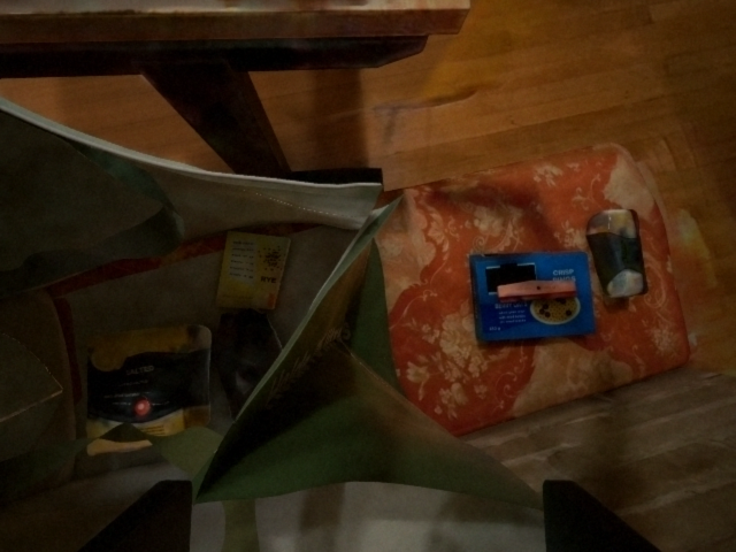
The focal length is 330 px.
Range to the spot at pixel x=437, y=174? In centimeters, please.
About 102.8 centimeters
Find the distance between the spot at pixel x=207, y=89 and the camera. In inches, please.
About 15.1 inches
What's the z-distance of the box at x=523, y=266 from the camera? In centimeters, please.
About 55.3 centimeters
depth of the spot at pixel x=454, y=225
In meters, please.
About 0.582 meters
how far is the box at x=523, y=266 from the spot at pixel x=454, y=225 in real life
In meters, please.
About 0.132 meters
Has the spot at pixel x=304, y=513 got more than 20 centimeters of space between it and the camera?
Yes
